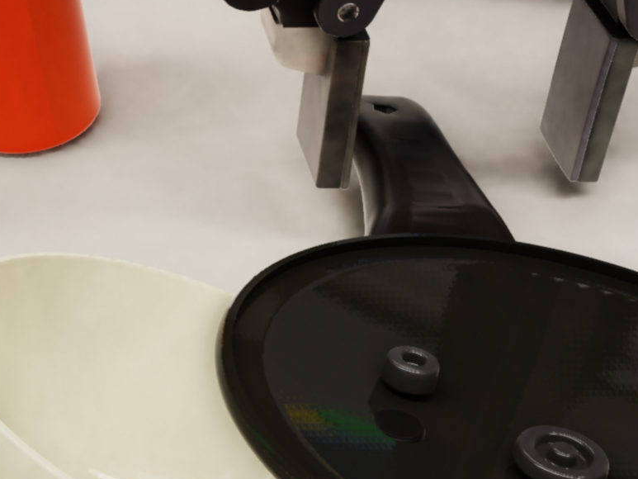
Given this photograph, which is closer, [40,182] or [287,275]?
[287,275]

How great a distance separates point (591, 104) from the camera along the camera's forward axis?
31.3 centimetres

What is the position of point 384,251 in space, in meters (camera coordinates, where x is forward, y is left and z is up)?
(0.289, -0.013, -0.002)

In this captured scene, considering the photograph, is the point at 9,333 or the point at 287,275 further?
the point at 287,275

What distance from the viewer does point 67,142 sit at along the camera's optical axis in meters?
0.359

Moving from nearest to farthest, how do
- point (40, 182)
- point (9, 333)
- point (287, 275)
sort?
point (9, 333), point (287, 275), point (40, 182)

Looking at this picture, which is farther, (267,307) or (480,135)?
(480,135)

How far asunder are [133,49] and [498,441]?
188 millimetres

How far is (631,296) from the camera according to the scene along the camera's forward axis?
0.292m

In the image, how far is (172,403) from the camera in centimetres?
26.0

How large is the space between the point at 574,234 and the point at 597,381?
0.060 meters

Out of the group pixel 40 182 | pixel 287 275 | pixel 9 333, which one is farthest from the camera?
pixel 40 182

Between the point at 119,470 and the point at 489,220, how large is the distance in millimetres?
98

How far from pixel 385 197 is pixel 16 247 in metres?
0.084

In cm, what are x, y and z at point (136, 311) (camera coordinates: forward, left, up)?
(25.8, 3.2, -1.3)

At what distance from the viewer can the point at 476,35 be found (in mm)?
386

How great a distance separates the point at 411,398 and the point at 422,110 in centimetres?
11.4

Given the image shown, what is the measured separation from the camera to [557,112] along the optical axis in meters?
0.330

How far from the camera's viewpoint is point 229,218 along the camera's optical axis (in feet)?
1.089

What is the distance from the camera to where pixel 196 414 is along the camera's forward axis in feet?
0.854

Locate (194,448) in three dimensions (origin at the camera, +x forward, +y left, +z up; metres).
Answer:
(0.259, 0.022, -0.037)

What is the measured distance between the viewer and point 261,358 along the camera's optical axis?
9.43 inches

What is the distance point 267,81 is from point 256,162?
0.114 ft
